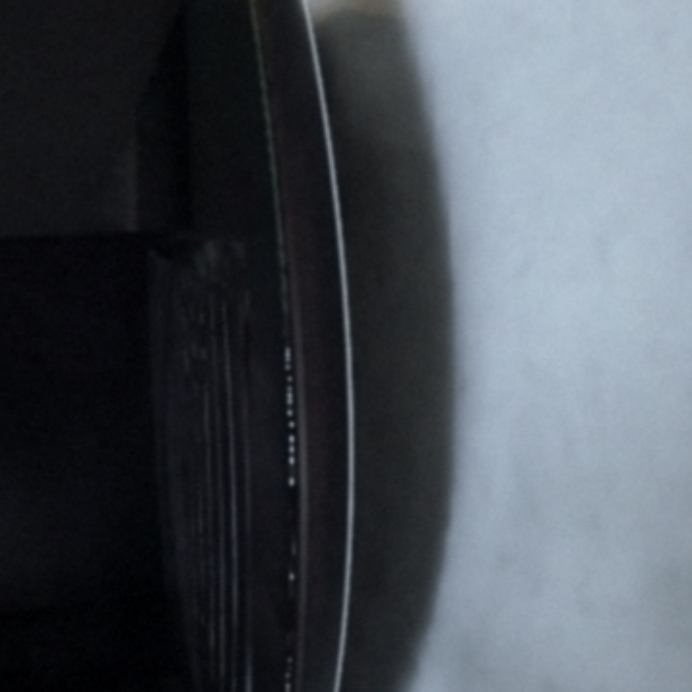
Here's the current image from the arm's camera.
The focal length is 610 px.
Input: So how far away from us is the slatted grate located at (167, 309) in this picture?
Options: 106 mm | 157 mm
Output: 157 mm
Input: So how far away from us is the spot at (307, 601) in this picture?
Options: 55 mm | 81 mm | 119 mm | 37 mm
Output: 81 mm
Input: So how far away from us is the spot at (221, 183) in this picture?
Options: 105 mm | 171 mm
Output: 105 mm
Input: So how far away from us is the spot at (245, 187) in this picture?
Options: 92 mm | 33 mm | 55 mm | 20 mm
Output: 92 mm
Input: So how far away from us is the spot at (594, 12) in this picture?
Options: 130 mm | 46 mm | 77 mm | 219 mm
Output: 77 mm
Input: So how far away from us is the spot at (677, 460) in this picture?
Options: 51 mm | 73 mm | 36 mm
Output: 73 mm
